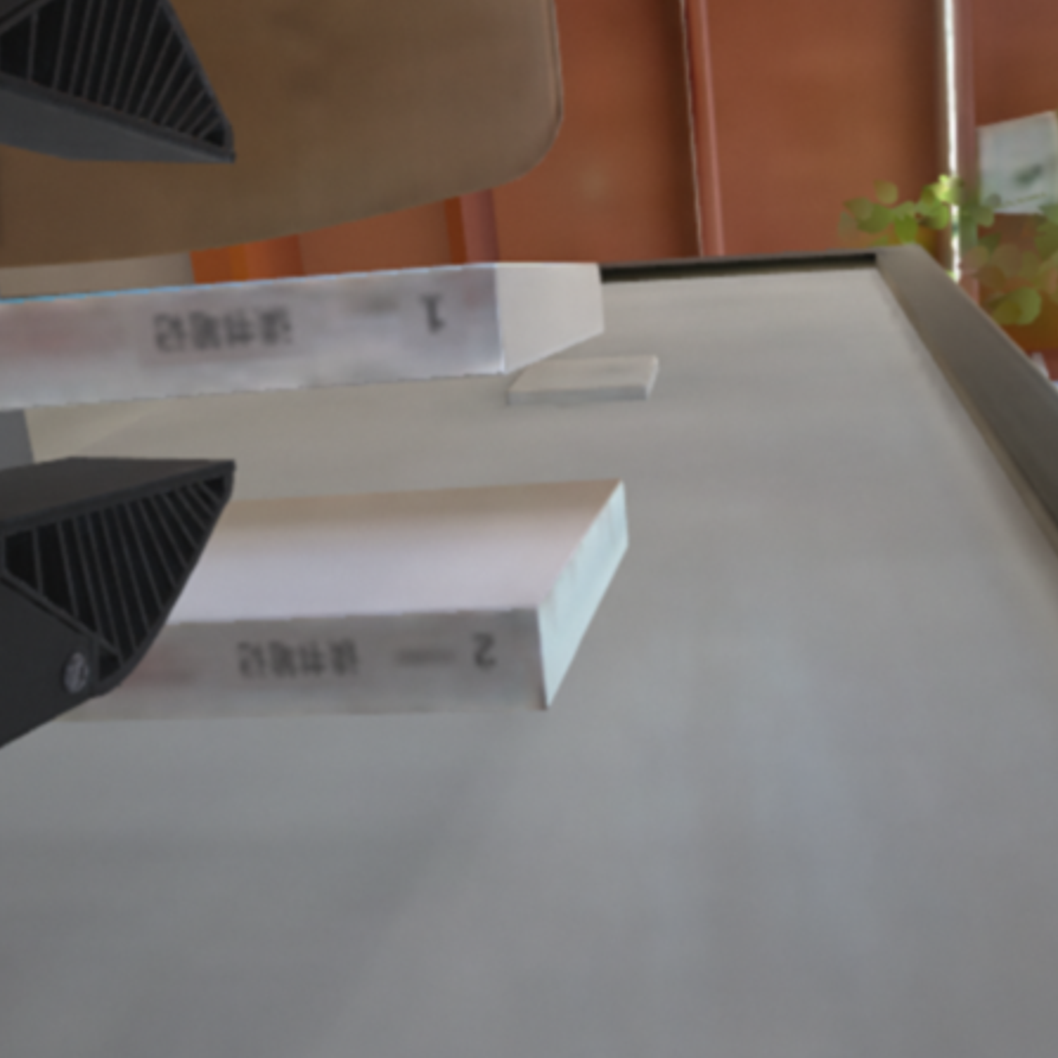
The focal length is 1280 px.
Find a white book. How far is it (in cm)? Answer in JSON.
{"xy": [323, 344], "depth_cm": 26.0}
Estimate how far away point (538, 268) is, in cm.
29.9
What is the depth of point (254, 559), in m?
0.350
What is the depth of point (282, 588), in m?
0.314
